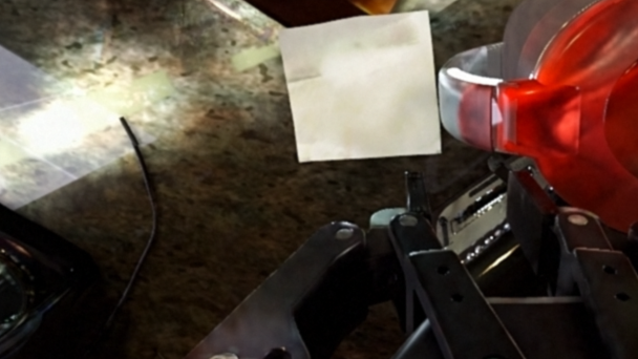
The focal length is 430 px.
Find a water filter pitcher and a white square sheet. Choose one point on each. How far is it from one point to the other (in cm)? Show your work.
Water filter pitcher: pixel (477, 88), depth ≈ 20.9 cm
White square sheet: pixel (356, 85), depth ≈ 46.3 cm
Difference across the image ≈ 8.0 cm
Depth difference = 46.3 − 20.9 = 25.4 cm
Straight-line distance = √(difference across the image² + depth difference²) = √(8.0² + 25.4²) = 26.6 cm
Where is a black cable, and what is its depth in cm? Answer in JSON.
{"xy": [153, 199], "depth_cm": 53.5}
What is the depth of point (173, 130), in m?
0.508
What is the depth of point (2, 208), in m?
0.566
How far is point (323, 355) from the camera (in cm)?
10.6
